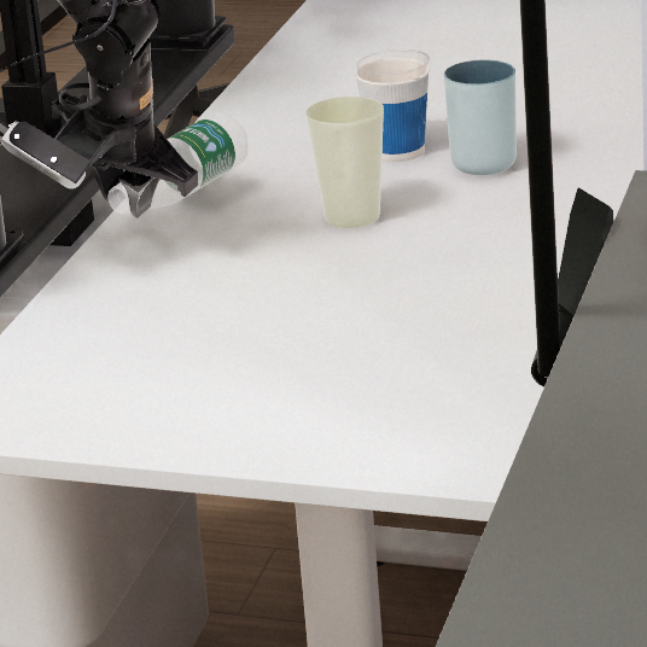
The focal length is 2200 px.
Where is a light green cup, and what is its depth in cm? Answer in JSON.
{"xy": [344, 120], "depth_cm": 213.2}
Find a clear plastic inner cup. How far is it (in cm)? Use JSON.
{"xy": [376, 63], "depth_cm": 227.9}
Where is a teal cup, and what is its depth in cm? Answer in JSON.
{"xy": [482, 141], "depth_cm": 218.4}
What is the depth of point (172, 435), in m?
1.77
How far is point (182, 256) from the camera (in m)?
2.09
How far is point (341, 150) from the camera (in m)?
2.07
